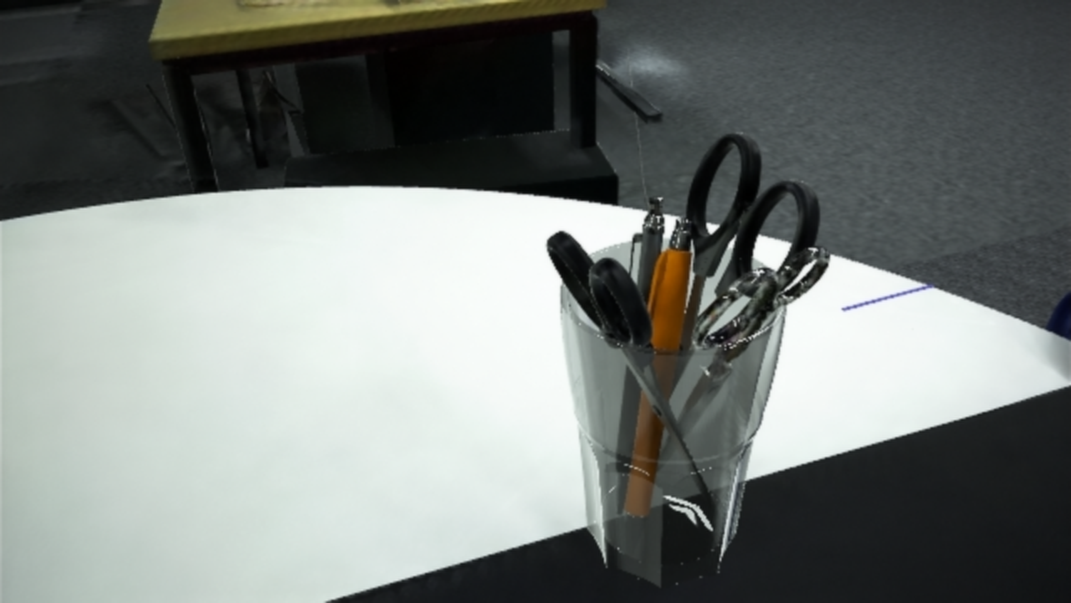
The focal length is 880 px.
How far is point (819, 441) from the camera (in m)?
0.42
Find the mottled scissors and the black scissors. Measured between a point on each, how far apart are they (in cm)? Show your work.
Mottled scissors: pixel (770, 304), depth ≈ 28.2 cm
Black scissors: pixel (707, 248), depth ≈ 32.2 cm
Gap across the image ≈ 2.4 cm
Depth gap = 32.2 - 28.2 = 4.0 cm
Total distance = sqrt(gap across the image^2 + depth gap^2) = sqrt(2.4^2 + 4.0^2) = 4.7 cm
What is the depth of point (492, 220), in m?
0.62
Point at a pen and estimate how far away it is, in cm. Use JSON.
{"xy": [650, 260], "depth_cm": 33.1}
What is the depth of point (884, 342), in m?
0.48
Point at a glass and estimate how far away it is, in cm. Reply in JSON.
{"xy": [685, 511], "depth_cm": 32.1}
